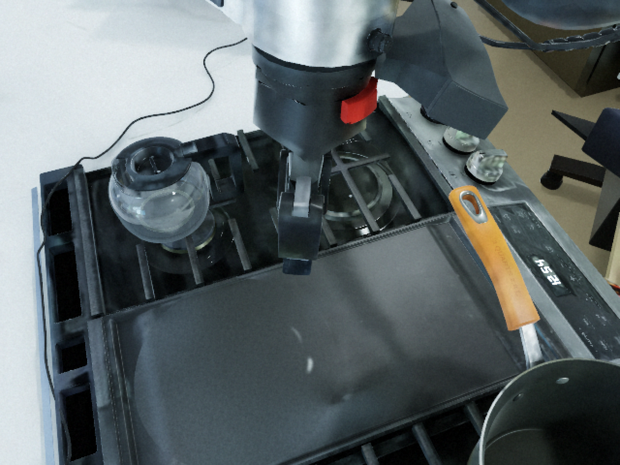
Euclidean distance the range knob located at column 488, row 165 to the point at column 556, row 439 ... 39.3 cm
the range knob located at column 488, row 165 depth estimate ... 77.4 cm
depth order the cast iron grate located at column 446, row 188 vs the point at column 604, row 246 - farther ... The point at column 604, row 246
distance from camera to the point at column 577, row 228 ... 186.7 cm
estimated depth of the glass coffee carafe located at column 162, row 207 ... 62.4 cm
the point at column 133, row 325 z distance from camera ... 61.7 cm
